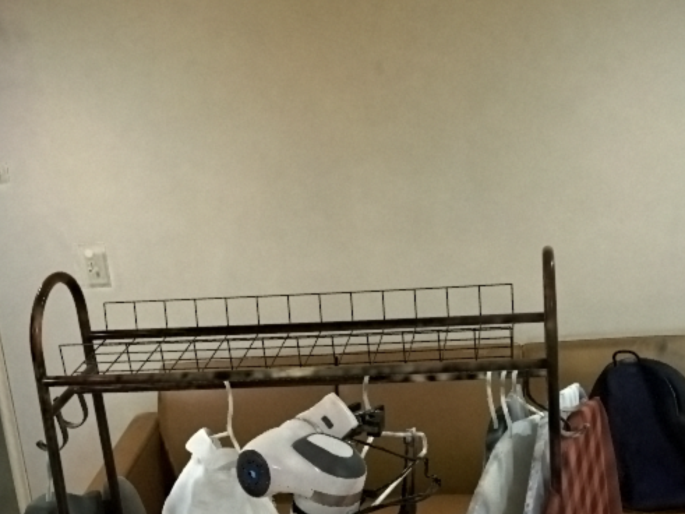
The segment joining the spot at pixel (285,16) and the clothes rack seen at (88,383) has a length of 6 feet.
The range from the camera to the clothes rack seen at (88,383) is 6 feet.
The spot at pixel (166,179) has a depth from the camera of 12 feet.
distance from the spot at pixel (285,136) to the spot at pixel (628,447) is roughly 5 feet
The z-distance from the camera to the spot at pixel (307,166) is 12 feet.
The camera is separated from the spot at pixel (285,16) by 12 feet.
